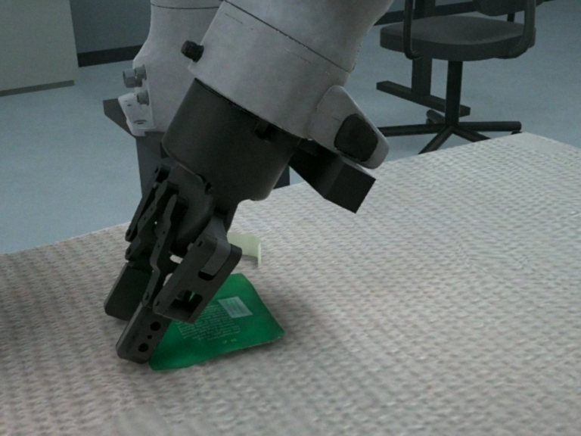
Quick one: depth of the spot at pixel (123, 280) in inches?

about 20 inches

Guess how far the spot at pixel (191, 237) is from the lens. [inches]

about 18 inches

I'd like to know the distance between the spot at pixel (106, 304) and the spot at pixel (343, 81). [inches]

about 9 inches

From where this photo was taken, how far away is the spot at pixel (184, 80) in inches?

about 33 inches

